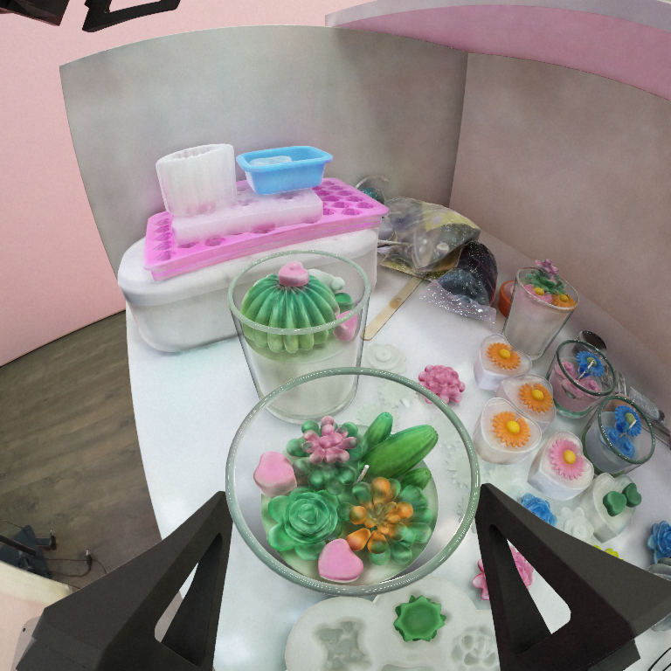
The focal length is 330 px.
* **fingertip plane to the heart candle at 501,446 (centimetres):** 6.7
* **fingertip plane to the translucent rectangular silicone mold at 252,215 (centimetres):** 17.2
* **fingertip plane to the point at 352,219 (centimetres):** 19.7
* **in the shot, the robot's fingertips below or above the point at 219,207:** below
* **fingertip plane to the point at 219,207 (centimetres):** 18.6
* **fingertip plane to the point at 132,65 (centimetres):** 18.7
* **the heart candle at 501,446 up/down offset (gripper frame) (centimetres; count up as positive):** -3.9
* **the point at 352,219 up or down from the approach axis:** up
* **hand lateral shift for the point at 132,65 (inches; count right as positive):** -7.2
